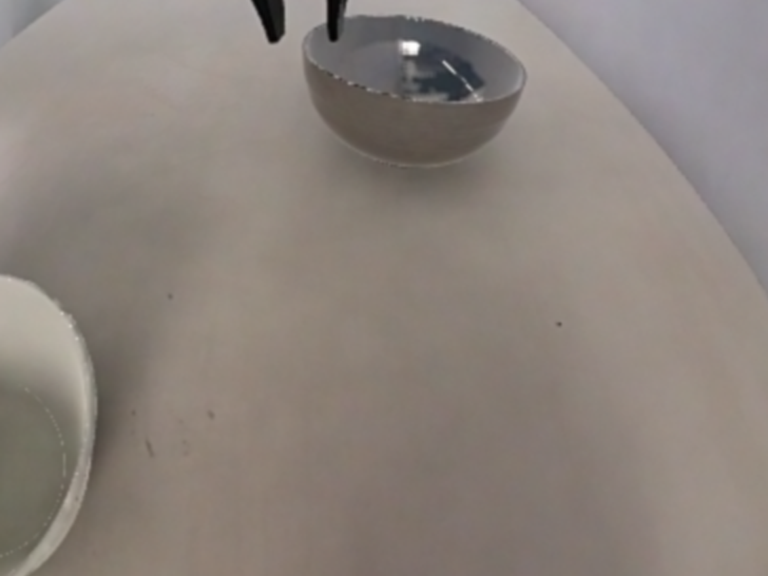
The steel bowl seen at [410, 112]: how wide? Report lengths in centimeters. A rough figure will do.
Answer:
Roughly 12 cm
What's the camera's distance to the steel bowl seen at [410, 112]? Report lengths in centimeters. A rough figure will do.
Answer:
Roughly 24 cm
